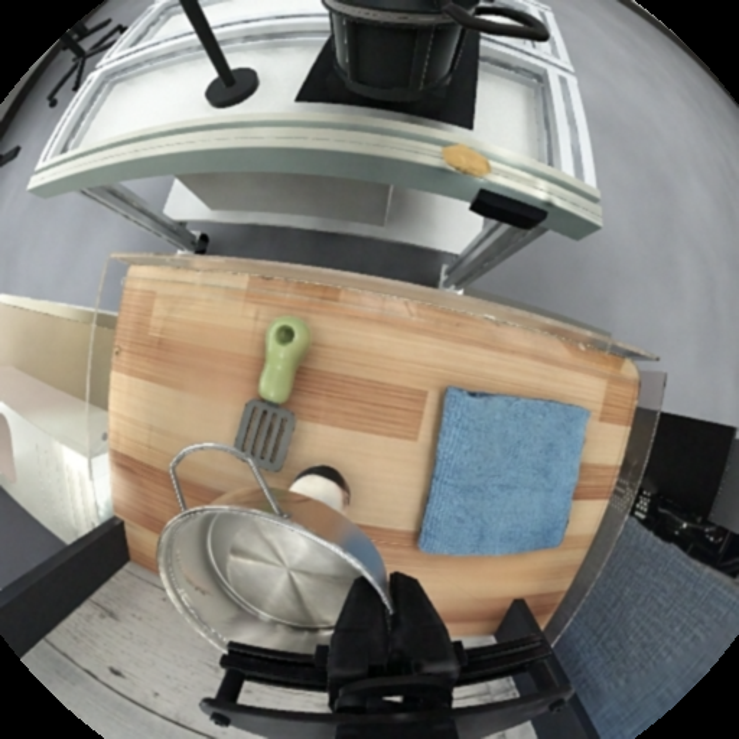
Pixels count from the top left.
What's nearer the camera in this picture, the white cabinet @ column 32, row 303 or the silver metal pot @ column 264, row 541? -> The silver metal pot
What's nearer the camera in this picture, pixel column 520, row 507 or pixel column 692, row 276? -> Pixel column 520, row 507
What's nearer the camera in this picture, pixel column 400, row 18 or pixel column 350, row 246? -> Pixel column 400, row 18
What's nearer the camera in this picture, the blue cloth @ column 514, row 445 or pixel column 142, row 212? -> The blue cloth @ column 514, row 445
Distance between the silver metal pot @ column 264, row 541 and the white cabinet @ column 32, row 303 please
Measure in mm. -> 468 millimetres
At what distance from the camera does pixel column 241, row 426 appear? Measure in mm. -> 168 millimetres
Could you estimate how far pixel column 282, row 387 is from the camera? Measure in mm. -> 159 millimetres
